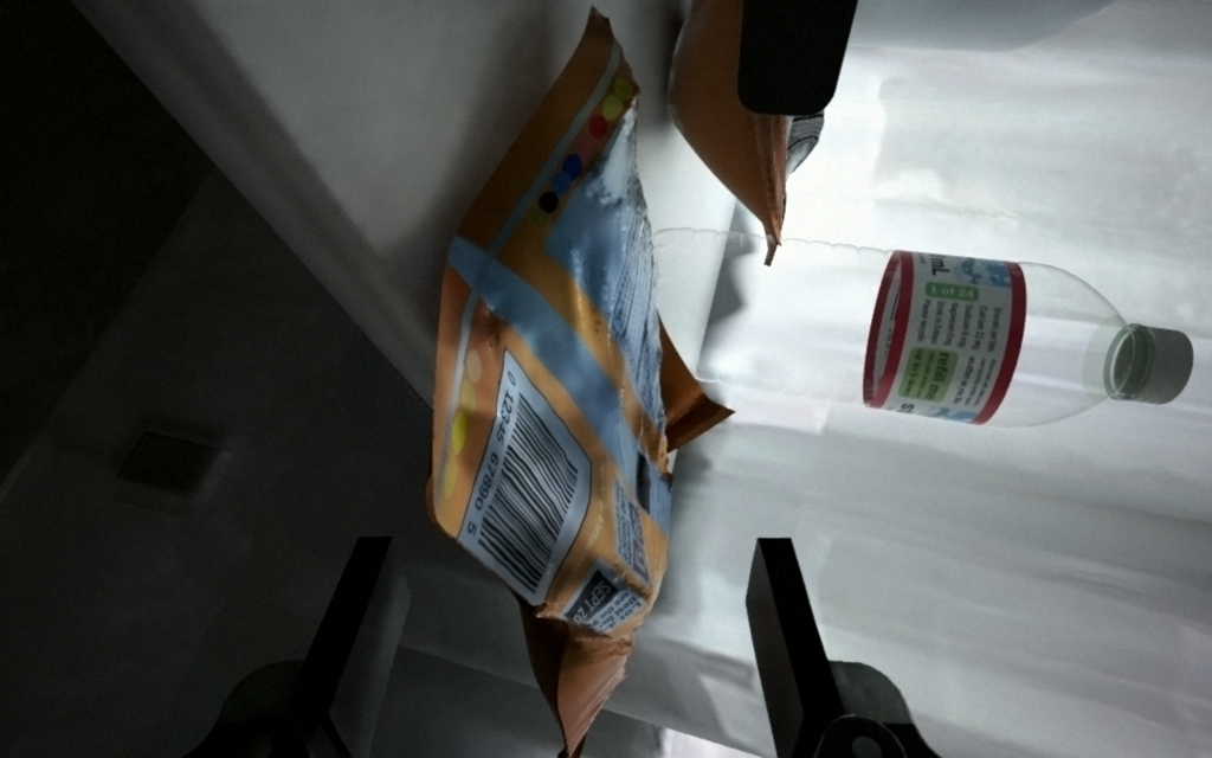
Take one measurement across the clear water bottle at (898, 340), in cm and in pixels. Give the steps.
Actual size ≈ 5.9 cm
Edges: (891, 410), (908, 251)
Size in the image = √((908 − 891)² + (410 − 251)²) = 160 px
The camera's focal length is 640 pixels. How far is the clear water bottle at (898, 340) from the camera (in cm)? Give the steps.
Distance from the camera = focal length × actual size ÷ size in the image = 640 × 5.9 ÷ 160 = 23.6 cm
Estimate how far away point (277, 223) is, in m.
0.094
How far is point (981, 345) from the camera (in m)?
0.217
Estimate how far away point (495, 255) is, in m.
0.111
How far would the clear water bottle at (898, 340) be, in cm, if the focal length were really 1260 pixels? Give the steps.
Distance from the camera = focal length × actual size ÷ size in the image = 1260 × 5.9 ÷ 160 = 46.5 cm
